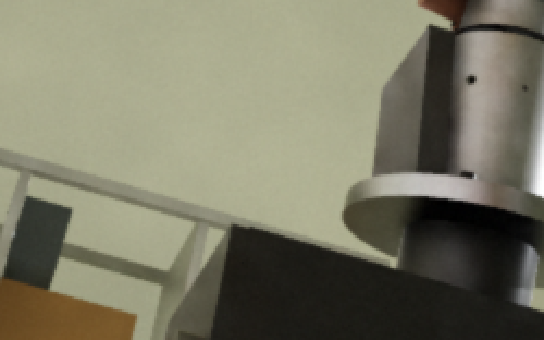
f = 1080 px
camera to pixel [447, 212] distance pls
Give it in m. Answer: 0.704
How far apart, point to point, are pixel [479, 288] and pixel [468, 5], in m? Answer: 0.211
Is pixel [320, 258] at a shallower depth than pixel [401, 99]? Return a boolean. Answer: True
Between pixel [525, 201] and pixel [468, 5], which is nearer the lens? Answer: pixel [525, 201]
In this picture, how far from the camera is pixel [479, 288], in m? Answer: 0.701
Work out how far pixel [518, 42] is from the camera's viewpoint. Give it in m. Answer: 0.755
